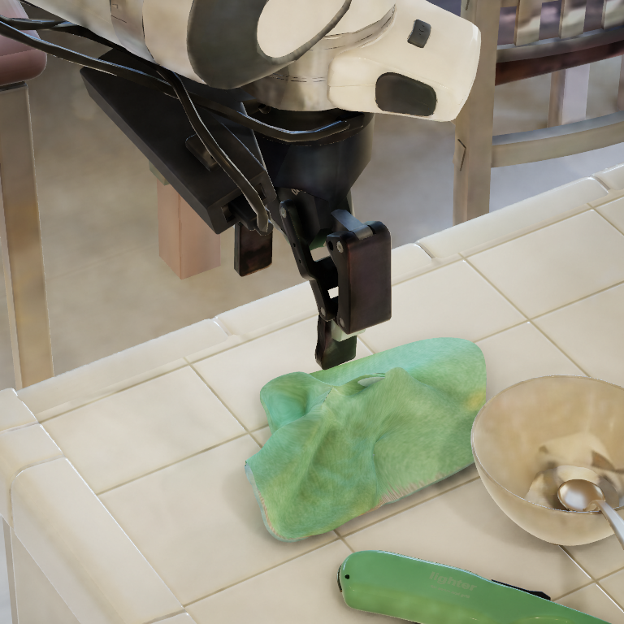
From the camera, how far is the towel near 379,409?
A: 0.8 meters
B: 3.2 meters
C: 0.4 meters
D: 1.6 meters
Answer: D
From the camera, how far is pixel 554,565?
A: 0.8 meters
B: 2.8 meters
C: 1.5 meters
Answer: C
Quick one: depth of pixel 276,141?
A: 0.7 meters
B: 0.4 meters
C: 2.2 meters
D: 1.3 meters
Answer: D
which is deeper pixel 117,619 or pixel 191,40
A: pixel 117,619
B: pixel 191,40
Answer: A
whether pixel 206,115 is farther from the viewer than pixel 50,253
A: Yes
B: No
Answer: B
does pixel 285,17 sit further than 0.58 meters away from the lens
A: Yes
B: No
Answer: A
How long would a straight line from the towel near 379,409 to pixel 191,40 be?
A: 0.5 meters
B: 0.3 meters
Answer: A
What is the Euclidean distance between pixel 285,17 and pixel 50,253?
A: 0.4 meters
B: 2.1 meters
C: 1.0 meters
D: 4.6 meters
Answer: B
